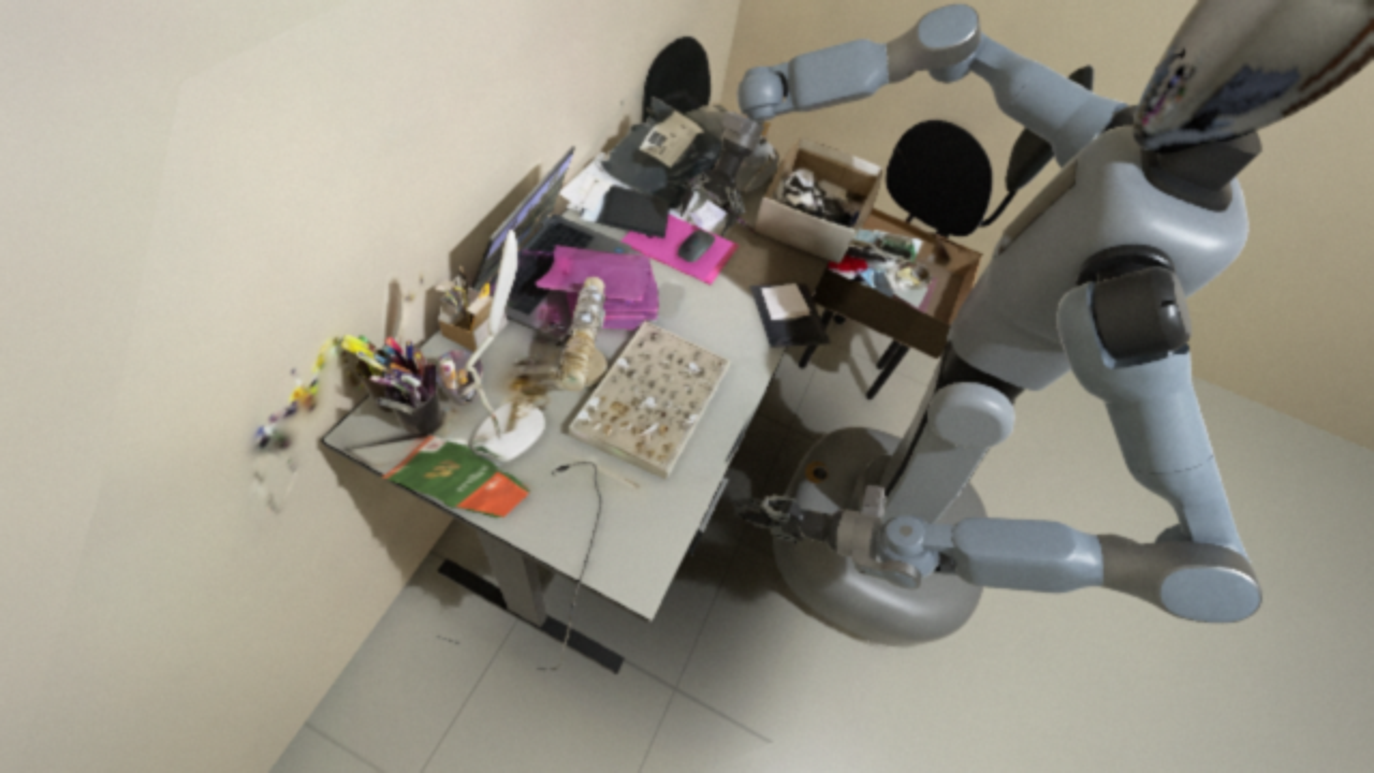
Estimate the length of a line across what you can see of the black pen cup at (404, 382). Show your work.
Actual size ≈ 17.1 cm
Opposite edges: (388, 337), (423, 433)
Size in the image = √((423 - 388)² + (433 - 337)²) = 102 px
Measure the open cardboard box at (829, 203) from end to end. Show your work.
Actual size ≈ 25.2 cm
Opposite edges: (771, 180), (867, 218)
Size in the image = √((867 - 771)² + (218 - 180)²) = 103 px
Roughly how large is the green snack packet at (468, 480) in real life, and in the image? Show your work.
Actual size ≈ 20.5 cm
Opposite edges: (408, 455), (519, 502)
Size in the image = √((519 - 408)² + (502 - 455)²) = 121 px
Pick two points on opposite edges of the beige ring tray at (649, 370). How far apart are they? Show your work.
Actual size ≈ 19.8 cm
Opposite edges: (605, 374), (697, 425)
Size in the image = √((697 - 605)² + (425 - 374)²) = 105 px
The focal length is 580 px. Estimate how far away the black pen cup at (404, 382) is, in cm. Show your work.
Distance from the camera = focal length · actual size / size in the image = 580 · 17.1 / 102 = 97.2 cm
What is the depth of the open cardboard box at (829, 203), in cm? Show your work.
Distance from the camera = focal length · actual size / size in the image = 580 · 25.2 / 103 = 141.9 cm
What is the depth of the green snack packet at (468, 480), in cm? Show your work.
Distance from the camera = focal length · actual size / size in the image = 580 · 20.5 / 121 = 98.3 cm
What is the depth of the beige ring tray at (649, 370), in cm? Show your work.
Distance from the camera = focal length · actual size / size in the image = 580 · 19.8 / 105 = 109.4 cm
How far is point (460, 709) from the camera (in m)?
1.41
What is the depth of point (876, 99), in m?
2.22
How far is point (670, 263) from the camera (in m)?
1.32
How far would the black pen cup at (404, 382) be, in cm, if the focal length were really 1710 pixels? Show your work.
Distance from the camera = focal length · actual size / size in the image = 1710 · 17.1 / 102 = 286.7 cm
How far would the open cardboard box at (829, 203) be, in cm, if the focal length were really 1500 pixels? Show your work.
Distance from the camera = focal length · actual size / size in the image = 1500 · 25.2 / 103 = 367.0 cm
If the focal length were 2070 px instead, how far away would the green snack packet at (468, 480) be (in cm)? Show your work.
Distance from the camera = focal length · actual size / size in the image = 2070 · 20.5 / 121 = 350.7 cm
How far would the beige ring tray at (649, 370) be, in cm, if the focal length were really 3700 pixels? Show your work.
Distance from the camera = focal length · actual size / size in the image = 3700 · 19.8 / 105 = 697.7 cm
